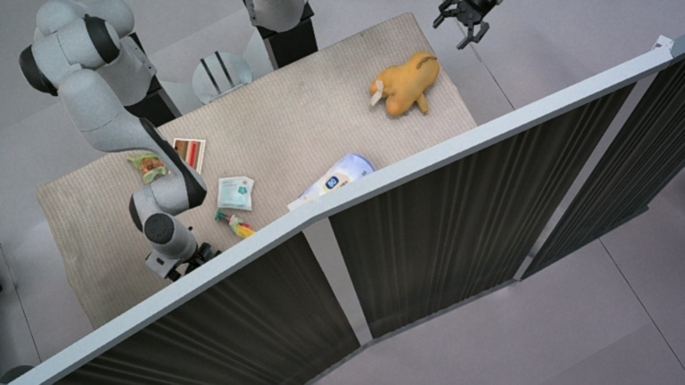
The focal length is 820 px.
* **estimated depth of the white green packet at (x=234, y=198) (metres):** 2.28
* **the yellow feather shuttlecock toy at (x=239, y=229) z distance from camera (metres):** 2.26
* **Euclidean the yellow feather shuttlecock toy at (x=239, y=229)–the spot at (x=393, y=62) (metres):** 0.65
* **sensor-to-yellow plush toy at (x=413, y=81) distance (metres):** 2.28
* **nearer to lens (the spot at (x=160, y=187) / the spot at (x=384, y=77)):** spot at (x=160, y=187)
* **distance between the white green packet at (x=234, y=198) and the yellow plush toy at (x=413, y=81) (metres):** 0.59
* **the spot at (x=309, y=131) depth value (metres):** 2.34
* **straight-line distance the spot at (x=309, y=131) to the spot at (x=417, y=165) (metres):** 1.19
